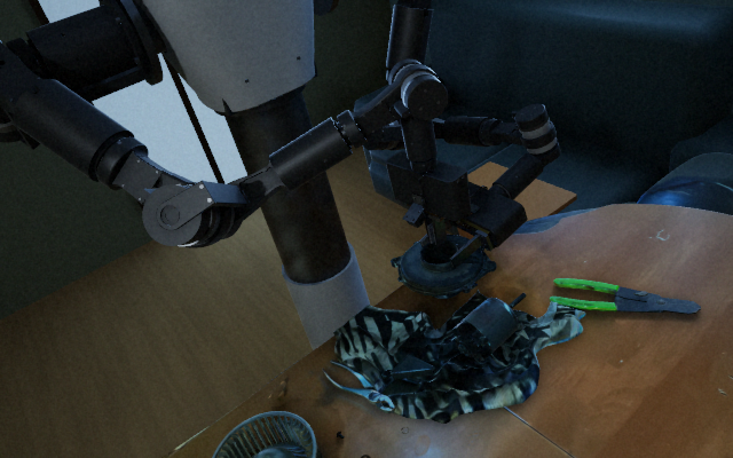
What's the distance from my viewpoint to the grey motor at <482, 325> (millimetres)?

844mm

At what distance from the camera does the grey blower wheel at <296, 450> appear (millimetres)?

818mm

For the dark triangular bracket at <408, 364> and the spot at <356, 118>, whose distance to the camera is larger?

the dark triangular bracket at <408, 364>

